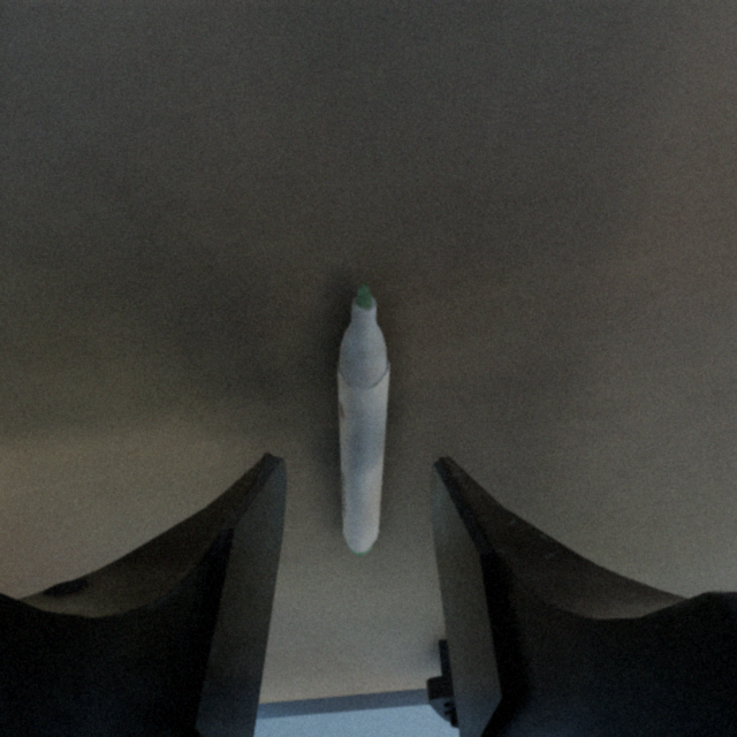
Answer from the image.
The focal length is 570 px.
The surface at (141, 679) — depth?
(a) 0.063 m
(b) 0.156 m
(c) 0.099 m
a
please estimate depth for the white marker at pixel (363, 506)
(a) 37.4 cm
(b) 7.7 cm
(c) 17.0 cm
c
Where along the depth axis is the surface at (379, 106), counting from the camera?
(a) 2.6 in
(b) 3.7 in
b
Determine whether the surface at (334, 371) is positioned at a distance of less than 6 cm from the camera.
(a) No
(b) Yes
a
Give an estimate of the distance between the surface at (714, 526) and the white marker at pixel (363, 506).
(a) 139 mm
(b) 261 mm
a
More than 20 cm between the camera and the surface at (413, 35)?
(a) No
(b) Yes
a
